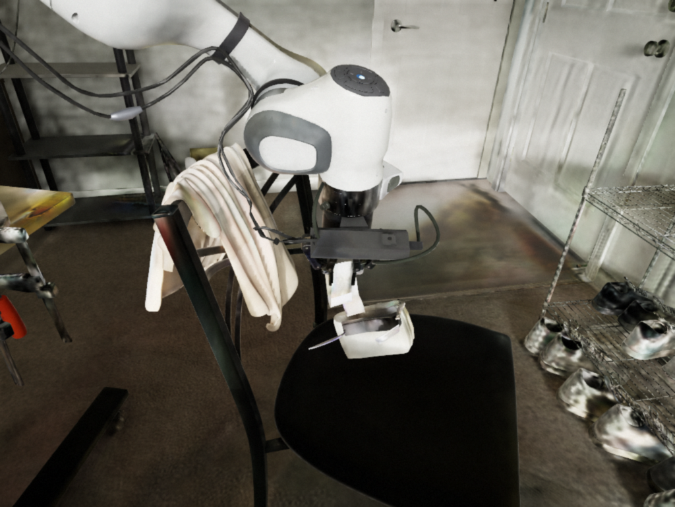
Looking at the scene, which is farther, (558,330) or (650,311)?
(558,330)

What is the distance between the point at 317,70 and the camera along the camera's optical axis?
0.59m

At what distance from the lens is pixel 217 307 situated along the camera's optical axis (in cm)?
62.0

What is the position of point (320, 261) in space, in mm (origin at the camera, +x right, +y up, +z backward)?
(-28, -13, -708)

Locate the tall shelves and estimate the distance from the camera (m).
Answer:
(140,210), 2.373 m

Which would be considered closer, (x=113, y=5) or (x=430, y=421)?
(x=113, y=5)

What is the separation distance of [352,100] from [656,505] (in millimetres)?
1290

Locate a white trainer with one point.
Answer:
(659, 344)

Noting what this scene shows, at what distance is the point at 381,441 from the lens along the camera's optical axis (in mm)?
766

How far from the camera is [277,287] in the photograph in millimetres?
849

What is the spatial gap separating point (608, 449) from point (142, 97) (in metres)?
2.45

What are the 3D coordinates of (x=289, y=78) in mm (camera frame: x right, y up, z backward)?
(-60, 219, -550)

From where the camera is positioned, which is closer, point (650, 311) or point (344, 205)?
point (344, 205)

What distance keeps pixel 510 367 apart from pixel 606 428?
1.940 ft

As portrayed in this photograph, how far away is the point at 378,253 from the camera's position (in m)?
0.56

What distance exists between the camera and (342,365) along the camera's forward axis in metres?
0.92

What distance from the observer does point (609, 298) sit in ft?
5.11

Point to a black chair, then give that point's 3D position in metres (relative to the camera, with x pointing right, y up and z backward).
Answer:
(341, 422), at (0.008, -0.307, -0.797)

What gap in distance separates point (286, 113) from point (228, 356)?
362mm

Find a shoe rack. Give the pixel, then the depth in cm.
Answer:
[583, 201], 140.7 cm

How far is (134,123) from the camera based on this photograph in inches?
82.18
